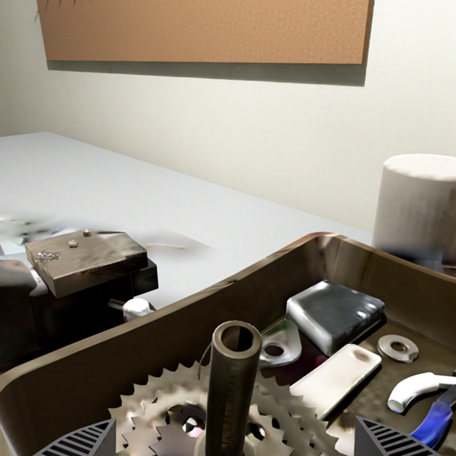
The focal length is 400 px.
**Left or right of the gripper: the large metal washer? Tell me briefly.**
That's right.

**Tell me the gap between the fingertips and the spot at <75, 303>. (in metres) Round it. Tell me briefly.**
Approximately 0.28 meters.

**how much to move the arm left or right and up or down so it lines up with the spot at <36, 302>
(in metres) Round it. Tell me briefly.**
Translate 0.18 meters to the left and 0.00 meters up.

